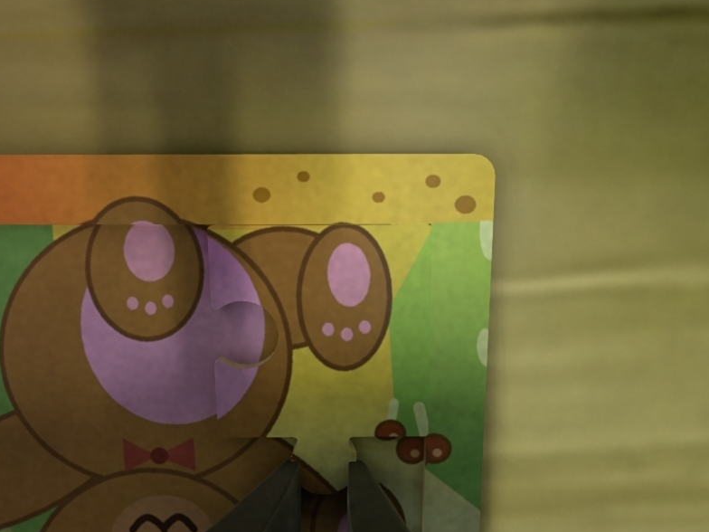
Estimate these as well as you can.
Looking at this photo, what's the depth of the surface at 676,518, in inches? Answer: 3.6 inches
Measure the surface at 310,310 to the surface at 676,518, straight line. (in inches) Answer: 3.6 inches
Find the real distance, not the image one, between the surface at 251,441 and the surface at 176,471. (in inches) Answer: 0.7 inches
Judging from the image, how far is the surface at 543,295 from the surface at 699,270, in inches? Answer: 1.2 inches
